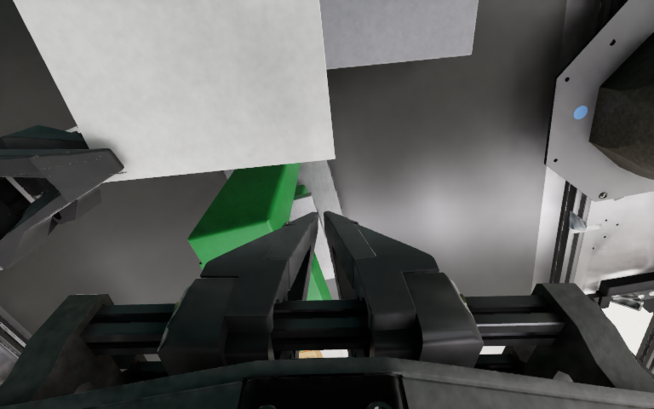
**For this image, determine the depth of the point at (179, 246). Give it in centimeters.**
41.3cm

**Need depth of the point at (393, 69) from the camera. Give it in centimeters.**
30.5cm

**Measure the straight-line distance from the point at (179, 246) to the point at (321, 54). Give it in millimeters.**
364mm

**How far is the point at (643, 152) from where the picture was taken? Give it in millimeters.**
247mm

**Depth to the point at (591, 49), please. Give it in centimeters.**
25.9cm

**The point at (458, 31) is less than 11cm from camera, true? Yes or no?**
No

